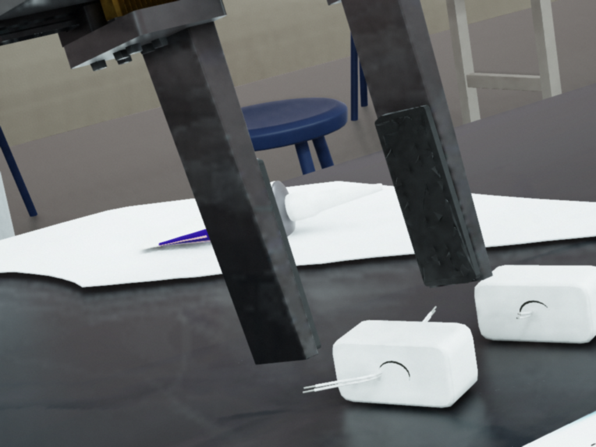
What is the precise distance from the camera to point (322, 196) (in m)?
0.612

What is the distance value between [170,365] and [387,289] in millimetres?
91

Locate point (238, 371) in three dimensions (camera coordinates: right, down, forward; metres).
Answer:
(-0.020, 0.049, 0.471)

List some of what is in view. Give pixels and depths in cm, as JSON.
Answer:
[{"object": "white block", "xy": [389, 373], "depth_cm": 41.5}]

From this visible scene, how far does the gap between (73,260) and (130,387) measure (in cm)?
17.5

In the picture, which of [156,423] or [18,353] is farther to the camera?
[18,353]

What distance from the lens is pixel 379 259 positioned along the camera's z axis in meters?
0.569

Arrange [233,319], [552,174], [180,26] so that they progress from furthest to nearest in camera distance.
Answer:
[552,174] > [233,319] > [180,26]

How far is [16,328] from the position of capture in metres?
0.561

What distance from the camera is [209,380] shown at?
46.7 cm

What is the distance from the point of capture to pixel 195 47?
354 millimetres

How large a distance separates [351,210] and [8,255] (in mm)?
166

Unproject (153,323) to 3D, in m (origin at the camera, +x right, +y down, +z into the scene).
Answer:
(-0.055, 0.038, 0.537)

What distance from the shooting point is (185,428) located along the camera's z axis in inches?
16.93

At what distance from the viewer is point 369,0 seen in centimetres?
40.7

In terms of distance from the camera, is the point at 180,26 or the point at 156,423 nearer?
the point at 180,26

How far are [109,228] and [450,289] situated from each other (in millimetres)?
228

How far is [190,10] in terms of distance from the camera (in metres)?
0.346
